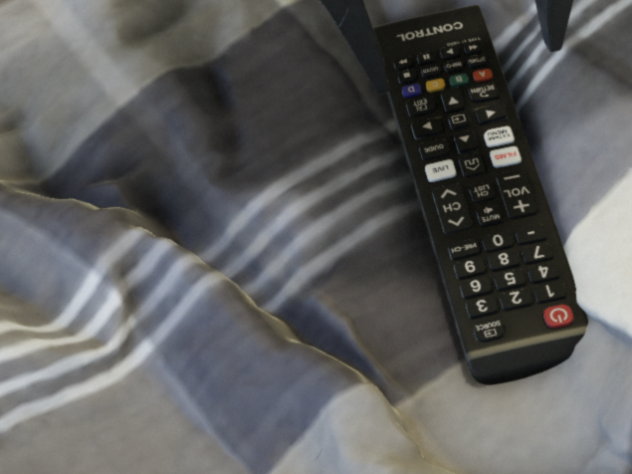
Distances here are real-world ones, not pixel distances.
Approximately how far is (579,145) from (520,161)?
2.2cm

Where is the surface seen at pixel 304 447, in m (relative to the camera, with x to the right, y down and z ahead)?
(-0.004, 0.068, 0.689)

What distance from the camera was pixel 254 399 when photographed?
69.6 centimetres

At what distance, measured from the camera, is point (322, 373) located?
27.01 inches

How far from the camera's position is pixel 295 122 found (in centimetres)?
77.2

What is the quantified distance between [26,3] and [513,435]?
10.15 inches

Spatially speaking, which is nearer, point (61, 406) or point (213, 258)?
point (61, 406)

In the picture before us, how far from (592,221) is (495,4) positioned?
0.396ft

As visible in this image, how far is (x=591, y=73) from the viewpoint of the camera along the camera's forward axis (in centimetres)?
77.1

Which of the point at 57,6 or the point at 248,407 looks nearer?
the point at 248,407

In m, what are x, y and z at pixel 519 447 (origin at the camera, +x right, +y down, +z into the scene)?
(0.066, 0.069, 0.695)

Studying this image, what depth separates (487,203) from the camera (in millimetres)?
744

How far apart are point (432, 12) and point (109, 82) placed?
13.1 cm

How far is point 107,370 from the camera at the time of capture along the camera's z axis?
27.84 inches

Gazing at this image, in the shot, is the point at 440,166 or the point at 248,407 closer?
the point at 248,407

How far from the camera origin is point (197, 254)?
752 mm

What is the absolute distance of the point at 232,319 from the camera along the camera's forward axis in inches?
27.69

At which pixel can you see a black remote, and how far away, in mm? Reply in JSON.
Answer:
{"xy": [471, 147], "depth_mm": 759}
